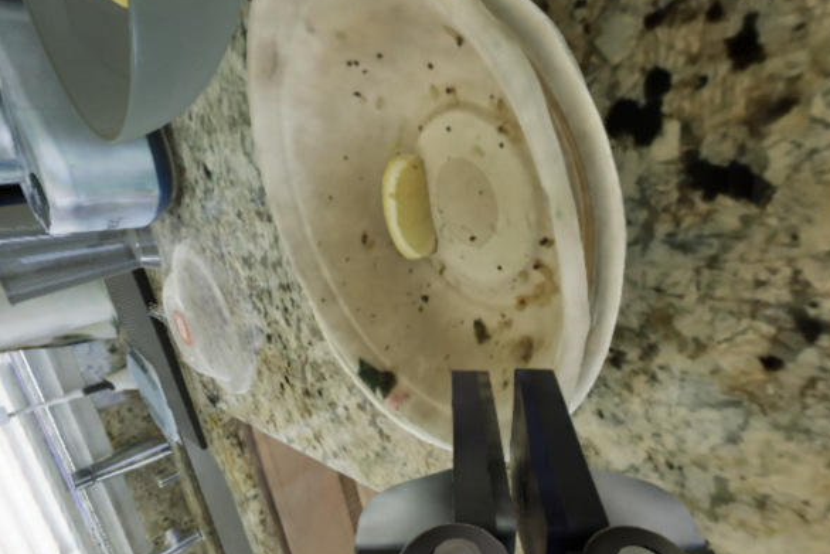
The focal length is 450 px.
- You're looking through the wrist camera. How would you move to aim straight at point (616, 9) in cm? A rough figure will do.
- 5 cm to the right, then 9 cm up
- You're looking through the wrist camera. How would you move to aim straight at the yellow lemon slice at (410, 199) in cm? A rough figure will do.
- 3 cm to the left, then 1 cm up
- You're looking through the wrist camera. How would you move to aim straight at point (309, 186) in cm? A rough figure will do.
- 9 cm to the left, then 2 cm up
- You're looking through the wrist camera. How would you move to aim straight at point (480, 36) in cm? A rough figure will do.
- 0 cm to the left, then 7 cm up
